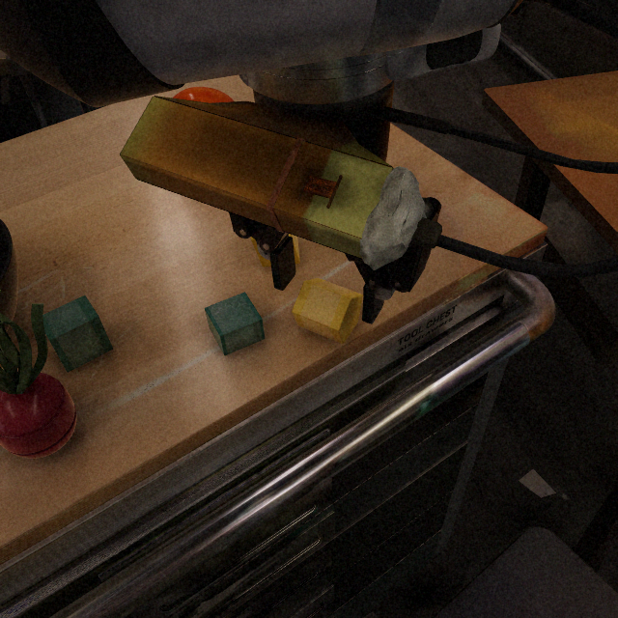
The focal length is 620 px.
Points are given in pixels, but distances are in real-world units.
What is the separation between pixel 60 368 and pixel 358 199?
30.4cm

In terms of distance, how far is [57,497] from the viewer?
0.392 meters

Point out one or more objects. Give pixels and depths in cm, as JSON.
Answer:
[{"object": "yellow pentagonal block", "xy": [322, 300], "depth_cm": 45.0}, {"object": "red toy radish", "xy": [47, 415], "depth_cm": 38.3}, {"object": "green cube", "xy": [73, 338], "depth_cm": 44.1}]

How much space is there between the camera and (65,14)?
15.2 centimetres

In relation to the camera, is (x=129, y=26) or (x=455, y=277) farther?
(x=455, y=277)

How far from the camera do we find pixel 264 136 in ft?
0.915

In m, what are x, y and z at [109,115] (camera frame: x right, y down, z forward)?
(-0.228, -0.221, 0.703)

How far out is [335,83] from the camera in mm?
284

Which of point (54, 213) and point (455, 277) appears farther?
point (54, 213)

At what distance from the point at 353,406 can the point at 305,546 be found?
21.1 centimetres

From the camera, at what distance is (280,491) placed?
0.412 m

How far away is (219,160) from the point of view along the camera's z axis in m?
0.280

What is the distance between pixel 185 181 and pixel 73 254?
0.303m

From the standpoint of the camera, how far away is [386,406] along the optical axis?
0.451 meters

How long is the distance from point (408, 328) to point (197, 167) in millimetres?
270

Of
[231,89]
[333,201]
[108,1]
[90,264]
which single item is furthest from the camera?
[231,89]

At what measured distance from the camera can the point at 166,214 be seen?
1.897 ft

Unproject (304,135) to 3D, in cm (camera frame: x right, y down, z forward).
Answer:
(-0.2, -7.9, 28.1)
